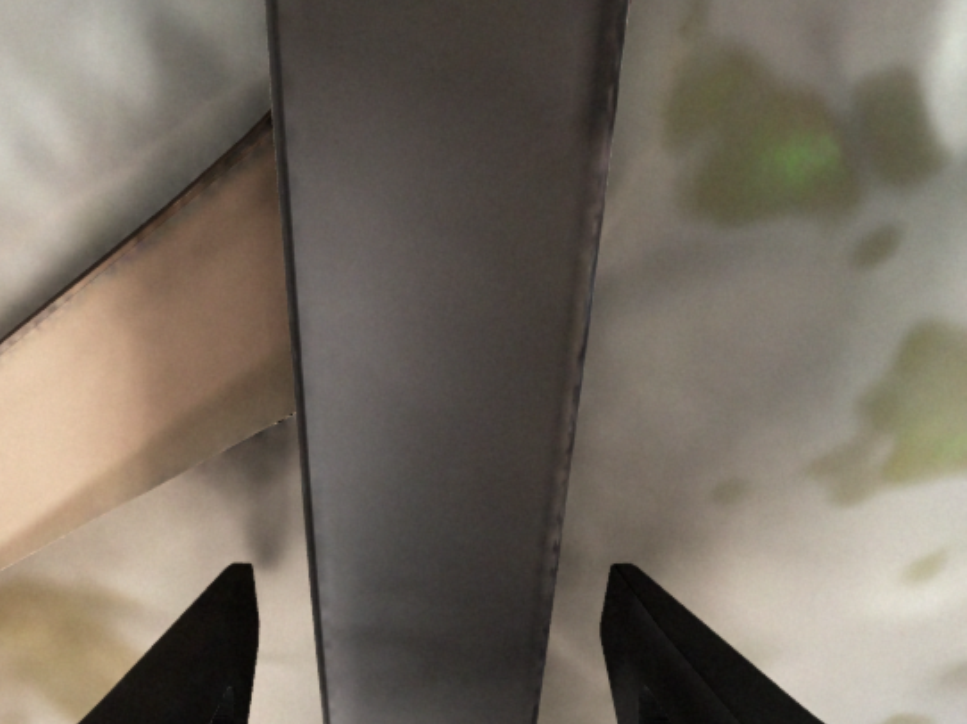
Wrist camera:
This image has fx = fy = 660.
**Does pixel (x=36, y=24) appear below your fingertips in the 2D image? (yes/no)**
No.

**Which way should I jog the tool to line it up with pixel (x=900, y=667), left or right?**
Right, that's it.

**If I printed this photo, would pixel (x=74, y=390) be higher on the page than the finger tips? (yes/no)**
Yes.

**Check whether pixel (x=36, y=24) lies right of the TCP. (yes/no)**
No

